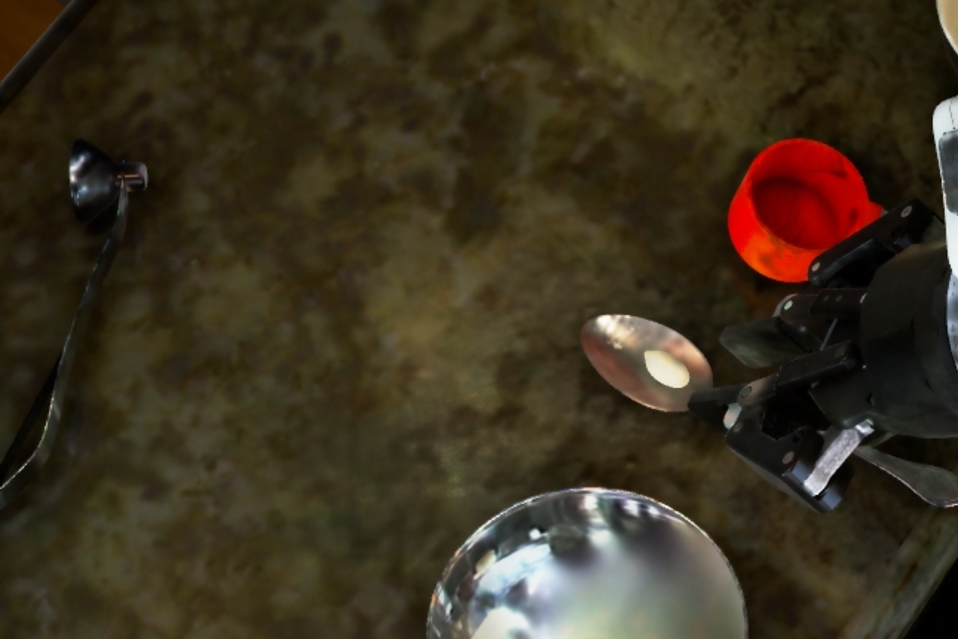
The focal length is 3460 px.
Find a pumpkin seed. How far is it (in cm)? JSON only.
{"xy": [655, 364], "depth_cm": 143.7}
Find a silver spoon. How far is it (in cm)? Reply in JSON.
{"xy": [630, 376], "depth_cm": 143.6}
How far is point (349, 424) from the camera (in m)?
1.439
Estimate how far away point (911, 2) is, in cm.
152.6
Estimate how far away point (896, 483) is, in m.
1.415
